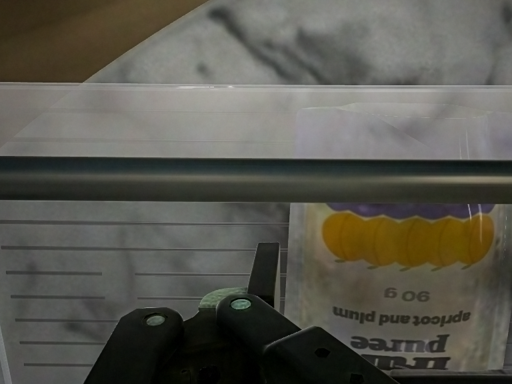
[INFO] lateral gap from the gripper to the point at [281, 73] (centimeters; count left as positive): 3.8
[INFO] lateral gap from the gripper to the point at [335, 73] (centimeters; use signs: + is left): 2.0
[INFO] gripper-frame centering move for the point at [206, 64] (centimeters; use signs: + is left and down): 6.2, -6.4
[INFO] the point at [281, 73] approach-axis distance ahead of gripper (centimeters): 0.9
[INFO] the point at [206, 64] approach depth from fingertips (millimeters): 9
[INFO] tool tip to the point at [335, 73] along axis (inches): 0.3
